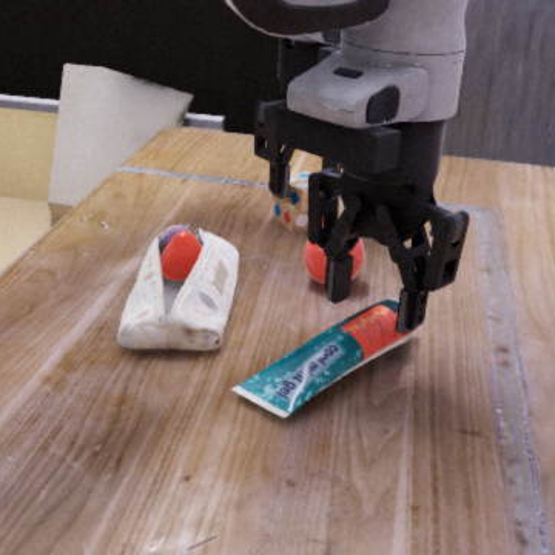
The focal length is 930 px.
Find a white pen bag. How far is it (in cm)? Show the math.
Pixel: (171, 321)
Edges: (136, 282), (231, 307)
Span in pixels = sqrt((231 - 136)^2 + (307 - 282)^2) = 98 px
Real span: about 8.5 cm
Distance = focal length * real span / span in pixels = 930 * 8.5 / 98 = 80.7 cm
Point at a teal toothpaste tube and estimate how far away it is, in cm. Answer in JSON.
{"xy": [376, 322], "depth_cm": 74.1}
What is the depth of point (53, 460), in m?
0.612
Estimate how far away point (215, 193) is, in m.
1.111
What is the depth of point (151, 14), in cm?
251.7
